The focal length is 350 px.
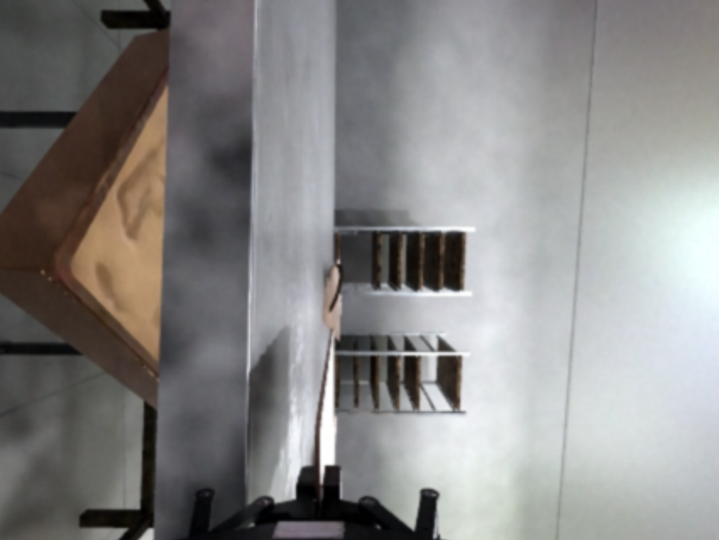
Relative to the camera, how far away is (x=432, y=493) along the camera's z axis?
13.0cm

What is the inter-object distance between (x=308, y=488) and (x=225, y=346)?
71mm

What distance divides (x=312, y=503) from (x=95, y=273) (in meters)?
0.387

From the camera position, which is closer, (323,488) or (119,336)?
(323,488)

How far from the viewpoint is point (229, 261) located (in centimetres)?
16.2

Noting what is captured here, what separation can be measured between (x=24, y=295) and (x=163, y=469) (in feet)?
1.108

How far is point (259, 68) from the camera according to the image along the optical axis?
18.0cm

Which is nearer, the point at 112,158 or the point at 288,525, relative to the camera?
the point at 288,525

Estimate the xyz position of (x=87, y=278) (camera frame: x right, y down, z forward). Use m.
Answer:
(-0.294, 0.010, 0.362)

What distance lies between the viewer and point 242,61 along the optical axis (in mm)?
171

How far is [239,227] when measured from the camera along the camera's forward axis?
164mm

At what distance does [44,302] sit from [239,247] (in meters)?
0.344

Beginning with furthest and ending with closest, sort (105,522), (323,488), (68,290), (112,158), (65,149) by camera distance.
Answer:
1. (105,522)
2. (65,149)
3. (112,158)
4. (68,290)
5. (323,488)

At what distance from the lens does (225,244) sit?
0.163 meters

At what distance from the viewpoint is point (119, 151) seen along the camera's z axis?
14.82 inches

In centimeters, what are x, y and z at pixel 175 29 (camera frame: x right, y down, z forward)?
(-9.1, -11.6, 17.1)

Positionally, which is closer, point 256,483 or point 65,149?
point 256,483

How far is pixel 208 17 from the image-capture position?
0.566 feet

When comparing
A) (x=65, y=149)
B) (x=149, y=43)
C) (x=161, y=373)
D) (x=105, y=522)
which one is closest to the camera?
(x=161, y=373)

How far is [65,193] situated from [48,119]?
1.449ft

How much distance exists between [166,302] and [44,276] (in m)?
0.258

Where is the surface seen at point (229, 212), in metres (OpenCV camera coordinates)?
(-0.063, -0.027, 0.164)

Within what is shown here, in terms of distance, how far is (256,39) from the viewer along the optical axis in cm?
17.4
